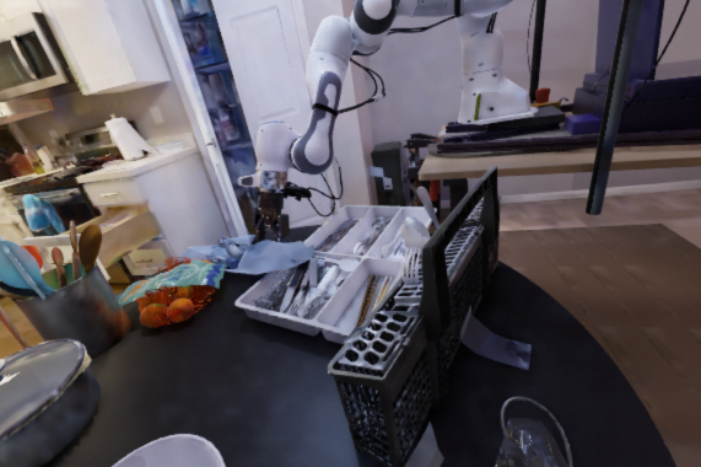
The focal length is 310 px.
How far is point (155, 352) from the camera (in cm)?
59.1
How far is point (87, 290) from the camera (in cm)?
58.3
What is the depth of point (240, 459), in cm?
38.5
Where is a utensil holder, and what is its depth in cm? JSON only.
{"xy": [71, 304], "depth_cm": 56.3}
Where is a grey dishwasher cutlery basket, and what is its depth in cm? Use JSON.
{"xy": [405, 342], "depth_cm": 30.1}
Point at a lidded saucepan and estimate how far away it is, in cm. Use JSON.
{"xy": [10, 380], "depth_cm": 43.2}
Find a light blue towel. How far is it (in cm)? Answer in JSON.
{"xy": [246, 262], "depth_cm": 72.2}
